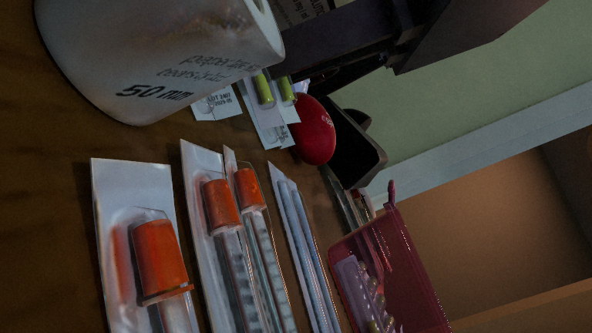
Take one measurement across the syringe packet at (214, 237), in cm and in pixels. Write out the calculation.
True size: about 2.0 cm
Opposite edges: (193, 243), (245, 230)
Size in pixels = sqrt((245 - 193)^2 + (243 - 230)^2) = 54 px
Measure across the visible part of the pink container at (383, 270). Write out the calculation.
True size: about 6.9 cm
Opposite edges: (337, 288), (419, 257)
Size in pixels = sqrt((419 - 337)^2 + (288 - 257)^2) = 88 px
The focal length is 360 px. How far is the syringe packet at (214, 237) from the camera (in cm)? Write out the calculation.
Distance from the camera = focal length * true size / size in pixels = 360 * 2.0 / 54 = 13.3 cm
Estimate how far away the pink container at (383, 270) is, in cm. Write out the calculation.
Distance from the camera = focal length * true size / size in pixels = 360 * 6.9 / 88 = 28.2 cm
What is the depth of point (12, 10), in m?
0.10
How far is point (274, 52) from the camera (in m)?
0.11
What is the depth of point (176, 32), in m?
0.10
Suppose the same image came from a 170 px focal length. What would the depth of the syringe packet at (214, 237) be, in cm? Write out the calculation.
Distance from the camera = focal length * true size / size in pixels = 170 * 2.0 / 54 = 6.3 cm
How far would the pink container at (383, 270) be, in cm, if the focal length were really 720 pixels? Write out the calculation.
Distance from the camera = focal length * true size / size in pixels = 720 * 6.9 / 88 = 56.5 cm
